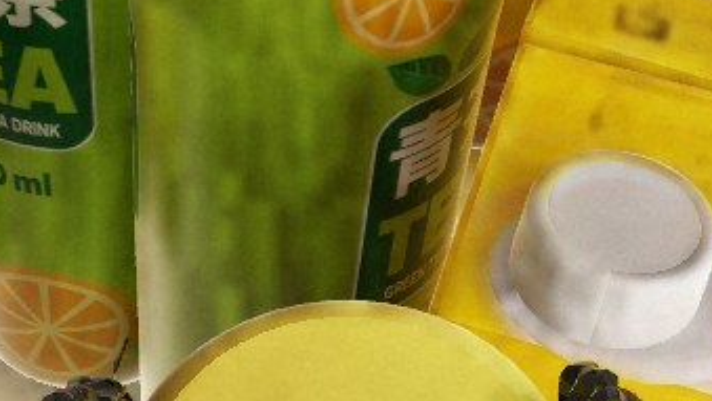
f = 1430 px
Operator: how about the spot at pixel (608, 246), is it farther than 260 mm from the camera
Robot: no
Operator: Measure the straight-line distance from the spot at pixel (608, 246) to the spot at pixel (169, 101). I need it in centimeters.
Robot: 11.7
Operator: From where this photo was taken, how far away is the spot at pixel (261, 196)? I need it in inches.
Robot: 10.9
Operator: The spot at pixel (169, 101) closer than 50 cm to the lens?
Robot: yes
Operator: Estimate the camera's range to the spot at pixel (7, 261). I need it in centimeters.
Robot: 36.6
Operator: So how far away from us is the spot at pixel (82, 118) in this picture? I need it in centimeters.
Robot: 32.7
